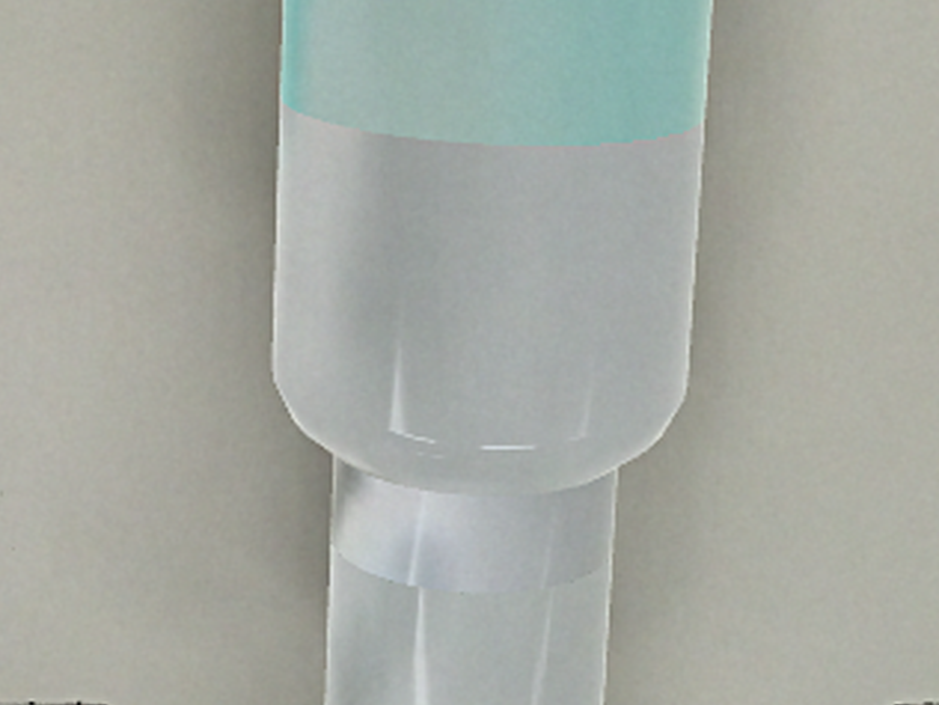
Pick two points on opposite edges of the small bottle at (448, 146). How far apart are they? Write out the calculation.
True size ≈ 3.8 cm
Endpoints: (279, 138), (701, 158)
Size in pixels = √((701 − 279)² + (158 − 138)²) = 422 px
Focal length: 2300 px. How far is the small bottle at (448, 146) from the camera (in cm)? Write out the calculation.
Depth = focal length × true size ÷ size in pixels = 2300 × 3.8 ÷ 422 = 20.7 cm
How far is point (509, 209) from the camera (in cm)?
19.5
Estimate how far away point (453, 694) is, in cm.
21.0
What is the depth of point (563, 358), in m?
0.199
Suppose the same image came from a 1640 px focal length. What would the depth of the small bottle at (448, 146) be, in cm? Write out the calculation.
Depth = focal length × true size ÷ size in pixels = 1640 × 3.8 ÷ 422 = 14.8 cm
